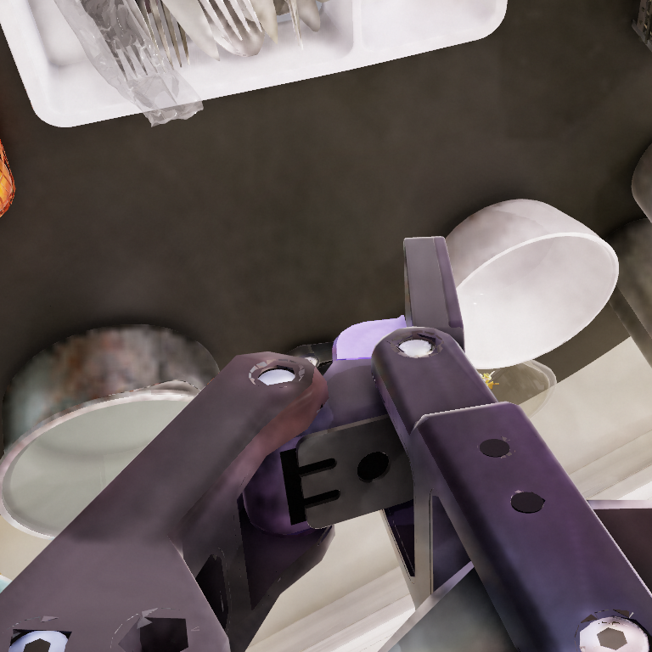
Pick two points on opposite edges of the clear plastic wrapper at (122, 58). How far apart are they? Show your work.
Physical size: about 3.4 cm
Opposite edges: (101, 75), (149, 38)
Size in the image = sqrt((149 - 101)^2 + (75 - 38)^2) = 61 px
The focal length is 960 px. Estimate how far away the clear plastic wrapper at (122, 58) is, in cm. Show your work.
Depth = focal length * physical size / size in the image = 960 * 3.4 / 61 = 53.5 cm
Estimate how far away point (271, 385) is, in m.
0.118
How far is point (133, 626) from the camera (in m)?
0.083
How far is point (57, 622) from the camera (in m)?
0.083
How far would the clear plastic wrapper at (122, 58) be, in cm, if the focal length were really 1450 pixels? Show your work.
Depth = focal length * physical size / size in the image = 1450 * 3.4 / 61 = 80.8 cm
